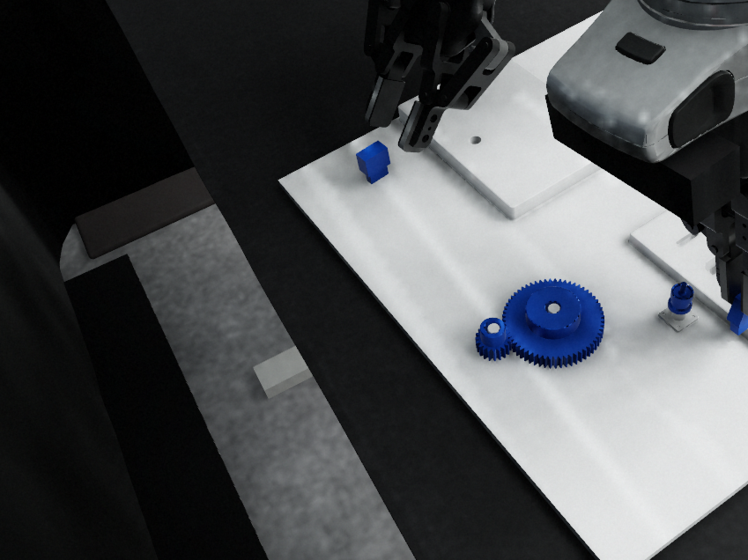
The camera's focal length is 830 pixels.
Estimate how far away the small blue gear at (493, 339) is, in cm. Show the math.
Actual span ~ 2.5 cm
Opposite edges: (493, 318), (493, 358)
Apparent span = 358 - 318 = 40 px
Distance = focal length * actual span / apparent span = 830 * 2.5 / 40 = 51.9 cm
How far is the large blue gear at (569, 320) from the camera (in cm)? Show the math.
Actual span ~ 5.9 cm
Opposite edges: (508, 331), (603, 315)
Apparent span = sqrt((603 - 508)**2 + (331 - 315)**2) = 96 px
Distance = focal length * actual span / apparent span = 830 * 5.9 / 96 = 51.0 cm
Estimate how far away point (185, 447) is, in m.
1.510
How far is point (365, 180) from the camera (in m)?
0.632
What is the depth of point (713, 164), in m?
0.316
